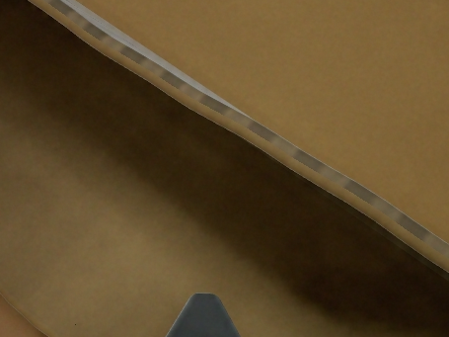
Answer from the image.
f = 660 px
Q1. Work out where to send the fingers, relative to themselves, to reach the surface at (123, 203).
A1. Left: 1.8 centimeters; up: 0.2 centimeters; forward: 3.7 centimeters

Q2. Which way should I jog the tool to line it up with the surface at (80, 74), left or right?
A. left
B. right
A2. A. left

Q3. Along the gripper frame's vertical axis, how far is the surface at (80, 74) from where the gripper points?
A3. Up: 2.0 centimeters

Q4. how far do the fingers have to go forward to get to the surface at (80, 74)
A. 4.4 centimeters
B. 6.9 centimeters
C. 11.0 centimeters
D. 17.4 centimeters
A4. B. 6.9 centimeters

